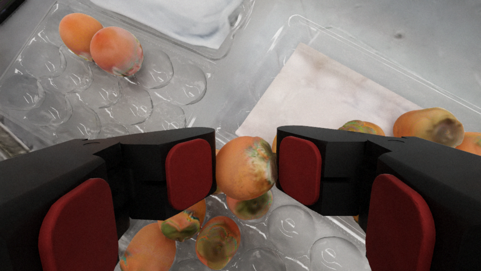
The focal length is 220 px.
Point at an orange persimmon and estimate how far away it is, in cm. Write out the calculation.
Location: (240, 160)
Edges: (246, 136), (246, 200)
Size in the image = 200 - 136 = 64 px
True size ≈ 3.9 cm
Depth = focal length × true size / size in the image = 220 × 3.9 / 64 = 13.4 cm
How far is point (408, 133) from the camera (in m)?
0.19
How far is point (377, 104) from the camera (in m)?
0.23
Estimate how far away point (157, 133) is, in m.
0.12
